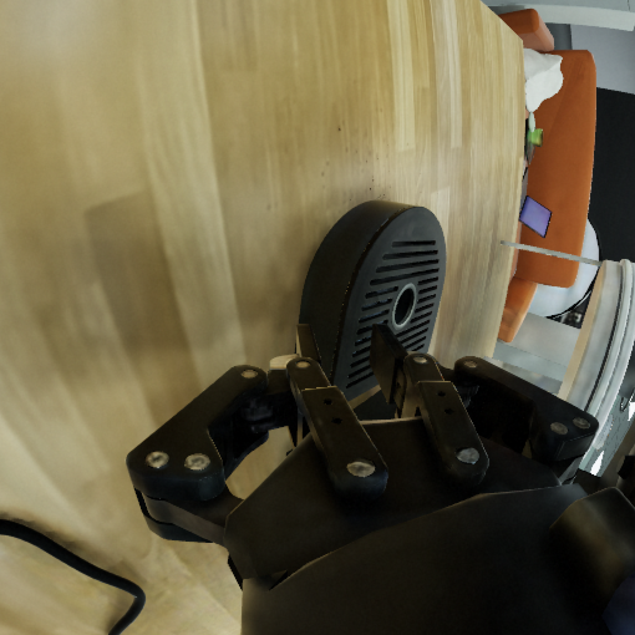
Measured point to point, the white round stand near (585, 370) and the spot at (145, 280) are 385 mm apart.
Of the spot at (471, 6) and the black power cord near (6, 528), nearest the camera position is the black power cord near (6, 528).
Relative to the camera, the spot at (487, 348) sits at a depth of 628 mm.
